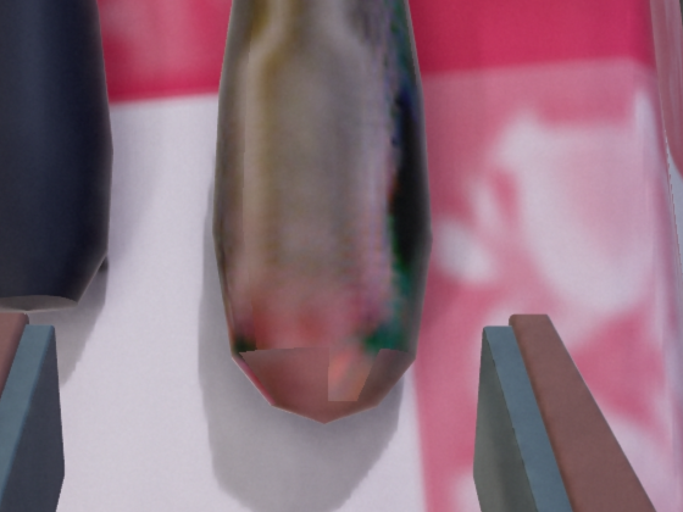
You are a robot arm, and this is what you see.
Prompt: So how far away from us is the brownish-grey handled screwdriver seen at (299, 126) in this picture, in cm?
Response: 21.9 cm.

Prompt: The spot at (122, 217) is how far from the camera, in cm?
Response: 25.8 cm.

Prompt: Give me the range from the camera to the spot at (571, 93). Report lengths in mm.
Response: 245 mm.

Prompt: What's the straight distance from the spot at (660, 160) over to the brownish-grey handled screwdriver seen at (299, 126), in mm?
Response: 68 mm.

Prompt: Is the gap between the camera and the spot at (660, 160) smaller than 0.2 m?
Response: Nope.

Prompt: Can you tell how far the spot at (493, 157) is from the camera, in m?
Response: 0.246 m.

